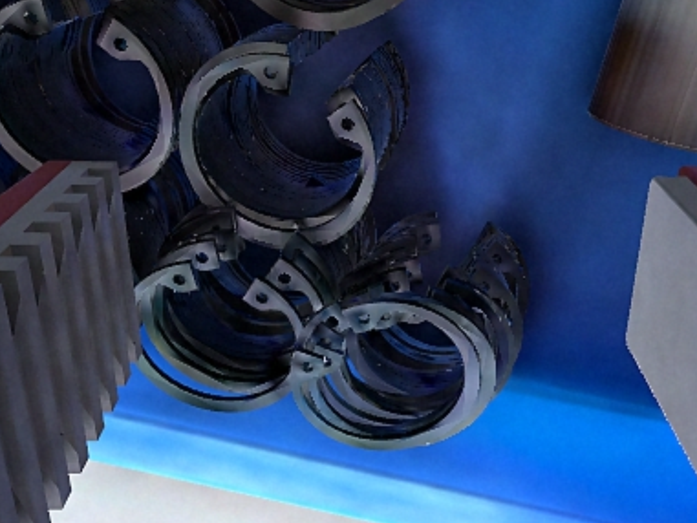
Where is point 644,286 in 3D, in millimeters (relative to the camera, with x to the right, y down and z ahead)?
(28, 2, 73)

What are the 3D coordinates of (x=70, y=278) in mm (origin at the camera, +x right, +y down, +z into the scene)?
(-21, 1, 62)

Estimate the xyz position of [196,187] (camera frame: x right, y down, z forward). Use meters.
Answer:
(-0.027, -0.013, 0.144)

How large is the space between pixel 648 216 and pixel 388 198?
10.3 cm

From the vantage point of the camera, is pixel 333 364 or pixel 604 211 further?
pixel 604 211

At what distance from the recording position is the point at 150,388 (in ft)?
0.541

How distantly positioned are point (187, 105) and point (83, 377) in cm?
8.0

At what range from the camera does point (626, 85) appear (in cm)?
14.3

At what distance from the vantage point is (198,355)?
15.7 centimetres

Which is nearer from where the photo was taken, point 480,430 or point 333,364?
point 333,364

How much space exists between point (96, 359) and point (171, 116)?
0.247ft

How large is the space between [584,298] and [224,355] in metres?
0.080

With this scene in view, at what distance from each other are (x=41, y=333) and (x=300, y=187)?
10.5 centimetres

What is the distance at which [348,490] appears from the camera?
159 millimetres

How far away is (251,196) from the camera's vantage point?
151mm

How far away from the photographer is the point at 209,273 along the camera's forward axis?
0.170 metres

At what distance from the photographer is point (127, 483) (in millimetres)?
204

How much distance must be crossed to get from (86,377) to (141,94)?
117mm

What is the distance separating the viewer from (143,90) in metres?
0.171

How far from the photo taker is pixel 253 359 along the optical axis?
15.8 centimetres
